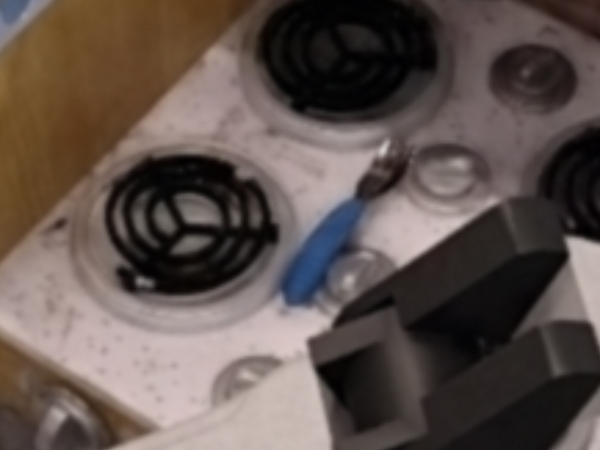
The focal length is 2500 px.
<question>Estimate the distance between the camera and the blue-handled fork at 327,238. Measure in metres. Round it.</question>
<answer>1.4 meters</answer>
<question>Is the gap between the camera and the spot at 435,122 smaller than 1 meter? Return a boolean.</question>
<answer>false</answer>
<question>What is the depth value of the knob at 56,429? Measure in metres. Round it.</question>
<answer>1.4 meters</answer>
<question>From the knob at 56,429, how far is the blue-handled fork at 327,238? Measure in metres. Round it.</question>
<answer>0.2 meters</answer>
